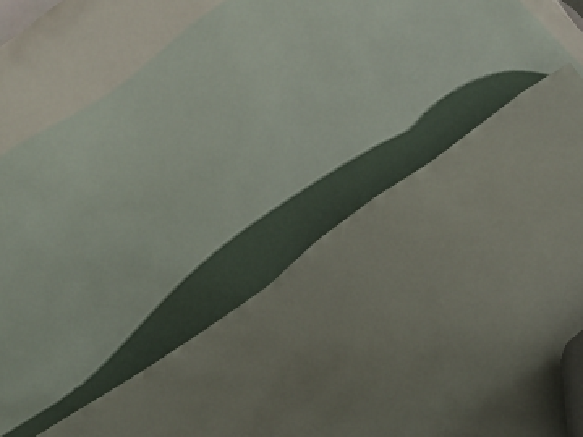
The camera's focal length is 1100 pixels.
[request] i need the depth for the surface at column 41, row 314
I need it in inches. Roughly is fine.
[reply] 3
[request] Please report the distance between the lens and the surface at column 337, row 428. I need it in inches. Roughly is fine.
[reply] 3
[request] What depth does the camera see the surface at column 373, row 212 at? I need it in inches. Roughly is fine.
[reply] 3
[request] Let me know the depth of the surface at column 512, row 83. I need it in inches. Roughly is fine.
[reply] 4
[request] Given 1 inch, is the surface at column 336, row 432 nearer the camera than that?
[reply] No.
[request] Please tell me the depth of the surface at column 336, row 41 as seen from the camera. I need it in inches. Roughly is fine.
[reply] 4
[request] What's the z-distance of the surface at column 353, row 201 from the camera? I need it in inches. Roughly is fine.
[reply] 3
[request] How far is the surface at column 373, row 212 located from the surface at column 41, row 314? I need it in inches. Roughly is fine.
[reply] 1
